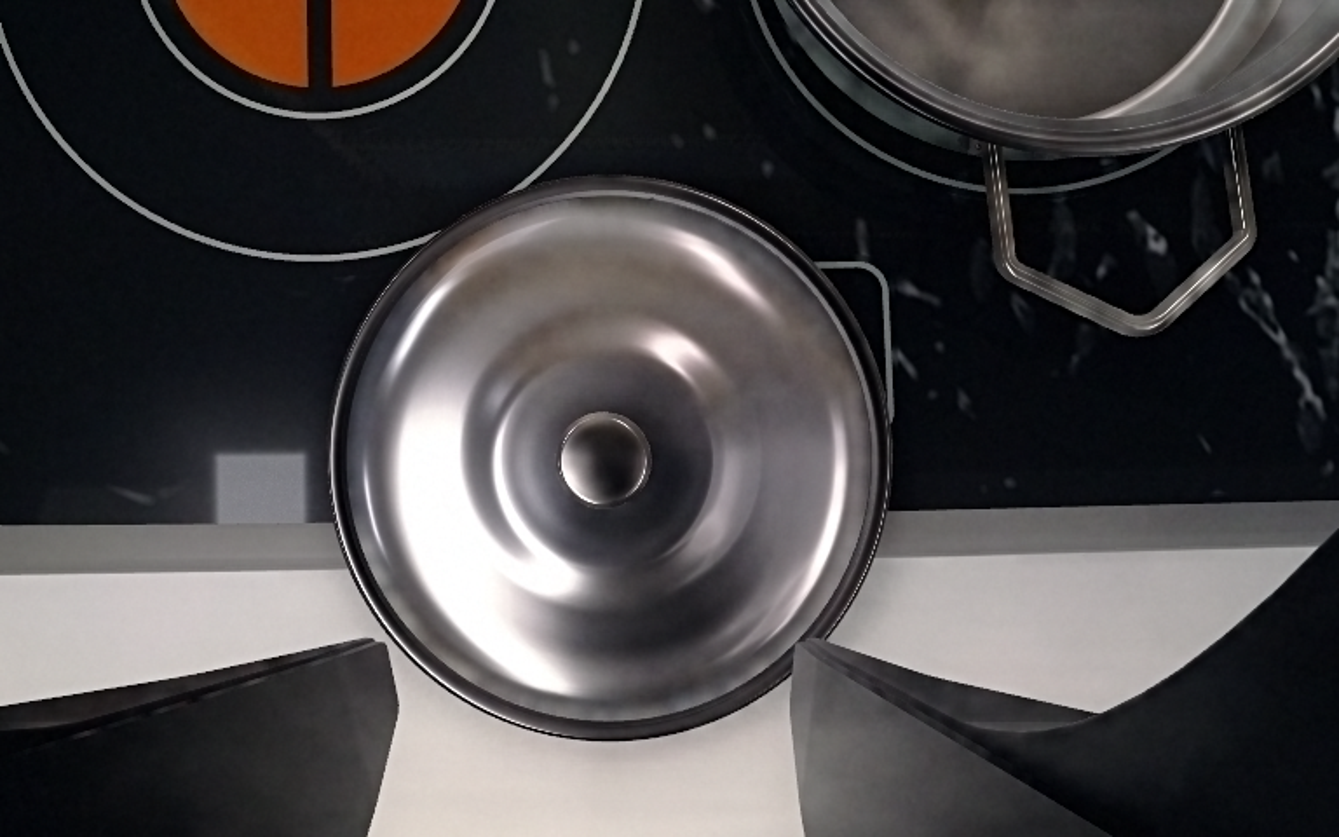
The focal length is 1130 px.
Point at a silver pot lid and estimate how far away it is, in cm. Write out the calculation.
Pixel: (663, 459)
Edge pixels: (609, 174), (609, 741)
Size in the image = 741 − 174 = 567 px
Real size ≈ 9.1 cm
Distance from the camera = focal length × real size ÷ size in the image = 1130 × 9.1 ÷ 567 = 18.1 cm
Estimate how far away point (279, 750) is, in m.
0.094
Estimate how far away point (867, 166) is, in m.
0.184
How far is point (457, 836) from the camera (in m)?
0.186
